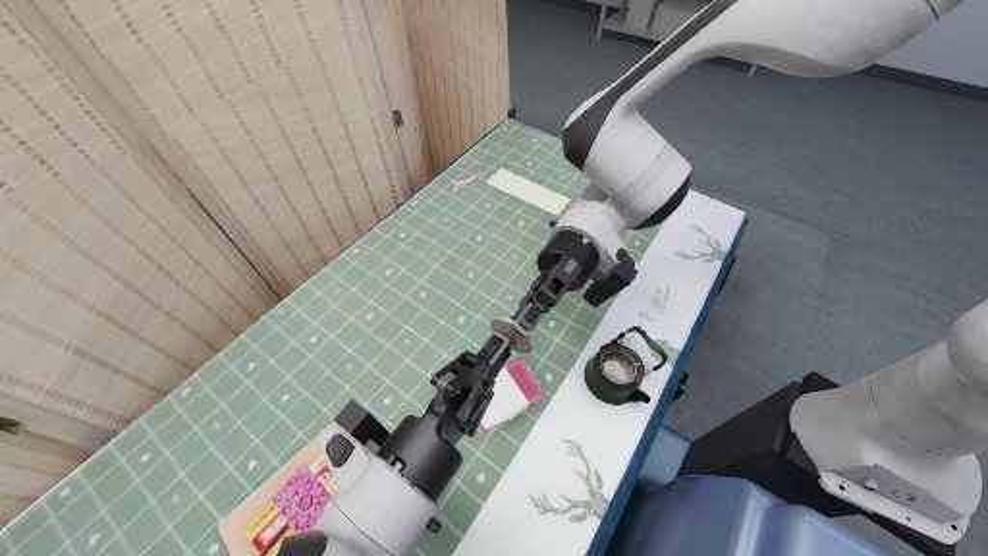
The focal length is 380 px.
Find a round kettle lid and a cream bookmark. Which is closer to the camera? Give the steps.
Round kettle lid: pixel (518, 346), depth ~ 45.9 cm
Cream bookmark: pixel (537, 192), depth ~ 95.2 cm
Compare the depths: 45.9 < 95.2
Closer: round kettle lid
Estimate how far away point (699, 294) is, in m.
0.768
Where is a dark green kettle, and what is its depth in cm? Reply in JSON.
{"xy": [618, 354], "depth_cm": 63.2}
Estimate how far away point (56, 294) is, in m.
0.536
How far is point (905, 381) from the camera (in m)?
0.443
